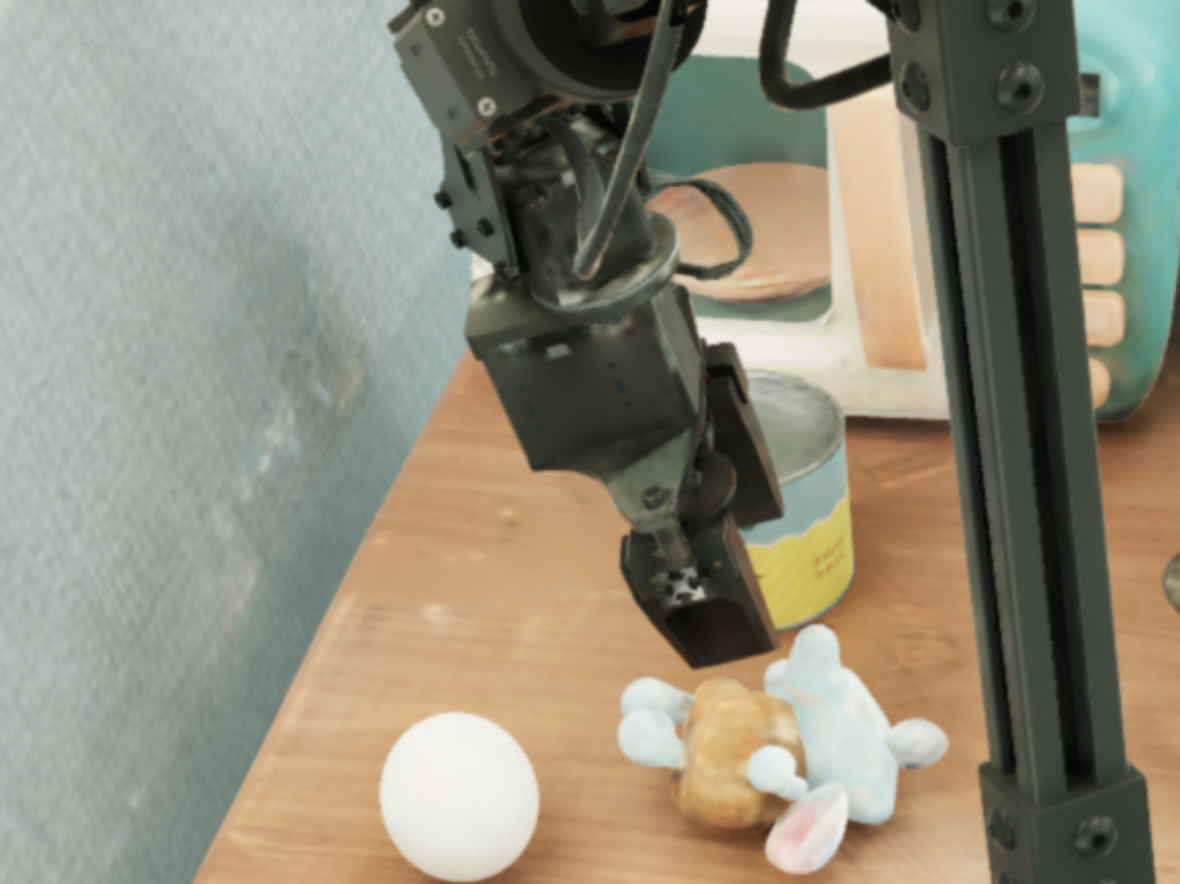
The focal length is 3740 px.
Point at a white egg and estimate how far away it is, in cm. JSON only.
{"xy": [455, 809], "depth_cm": 98.9}
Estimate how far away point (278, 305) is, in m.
1.27
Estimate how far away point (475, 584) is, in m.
1.13
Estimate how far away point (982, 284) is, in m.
0.63
